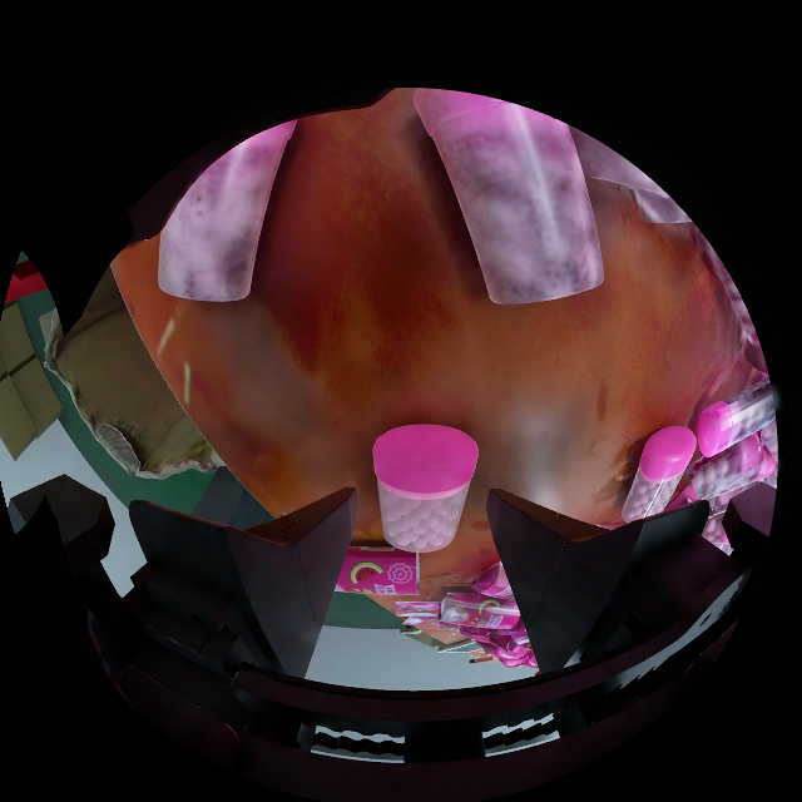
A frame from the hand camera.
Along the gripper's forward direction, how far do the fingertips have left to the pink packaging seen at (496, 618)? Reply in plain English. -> For the fingertips to be even with the pink packaging seen at (496, 618), the arm must advance 50 mm.
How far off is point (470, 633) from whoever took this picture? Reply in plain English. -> The distance between the camera and point (470, 633) comes out to 221 mm.
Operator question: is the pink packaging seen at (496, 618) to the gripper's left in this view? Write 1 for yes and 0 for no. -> 0
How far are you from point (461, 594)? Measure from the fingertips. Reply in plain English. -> Point (461, 594) is located 150 mm from the end effector's fingertips.
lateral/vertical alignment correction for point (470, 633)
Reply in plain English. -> Lining up the fingers on point (470, 633) means moving them 63 mm to the right and 222 mm down.
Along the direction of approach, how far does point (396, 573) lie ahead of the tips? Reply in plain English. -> Counting only the direction the gripper points, point (396, 573) is ahead of the jaw tips by 20 mm.
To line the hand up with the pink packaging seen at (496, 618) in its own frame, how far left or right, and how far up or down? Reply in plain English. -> The sideways and vertical offset from the gripper's axis to the pink packaging seen at (496, 618) is 70 mm to the right and 150 mm down.
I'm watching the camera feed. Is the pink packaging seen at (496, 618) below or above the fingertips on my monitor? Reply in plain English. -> The pink packaging seen at (496, 618) appears below the fingertips in the frame.
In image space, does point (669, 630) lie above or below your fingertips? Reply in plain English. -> Point (669, 630) appears below the fingertips in the image.
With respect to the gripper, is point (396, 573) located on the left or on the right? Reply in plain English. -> Measured against the claw, point (396, 573) lies left.
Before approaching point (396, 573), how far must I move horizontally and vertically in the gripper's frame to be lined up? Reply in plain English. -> The alignment correction needed for point (396, 573) in the tool frame is 11 mm to the left and 58 mm down.
